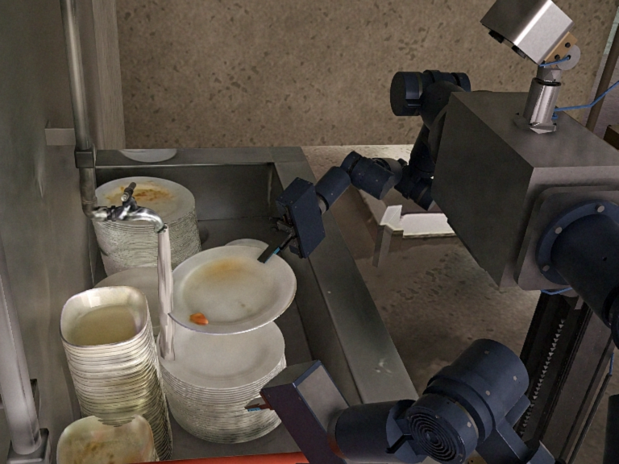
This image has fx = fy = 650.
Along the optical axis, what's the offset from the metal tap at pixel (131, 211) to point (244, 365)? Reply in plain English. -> I'd say 20.8 centimetres.
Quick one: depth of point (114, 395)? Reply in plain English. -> 100.6 centimetres, roughly.
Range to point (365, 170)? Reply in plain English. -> I'd say 139.3 centimetres.
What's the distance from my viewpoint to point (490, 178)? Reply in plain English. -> About 100.0 centimetres from the camera.
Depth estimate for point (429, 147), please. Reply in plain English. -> 121.1 centimetres, roughly.
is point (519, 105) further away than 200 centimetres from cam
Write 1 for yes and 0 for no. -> 0
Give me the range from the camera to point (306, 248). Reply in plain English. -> It's about 137.1 centimetres away.
